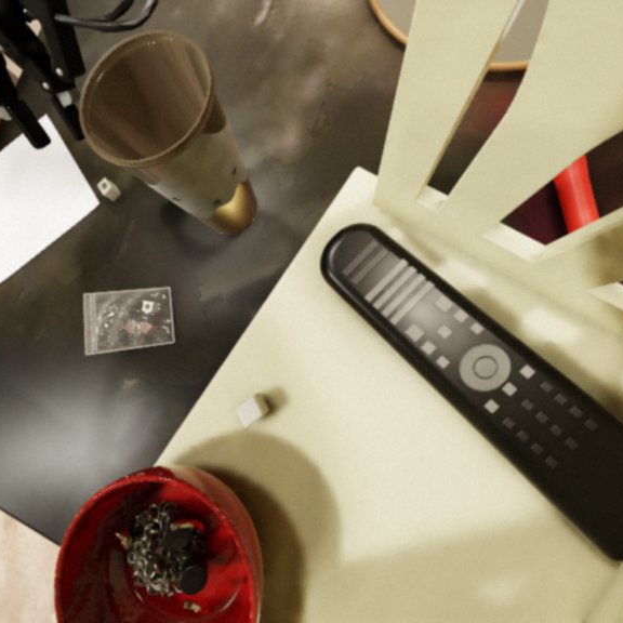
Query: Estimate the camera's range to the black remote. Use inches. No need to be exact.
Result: approx. 8 in
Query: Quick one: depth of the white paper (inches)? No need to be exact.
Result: approx. 15 in
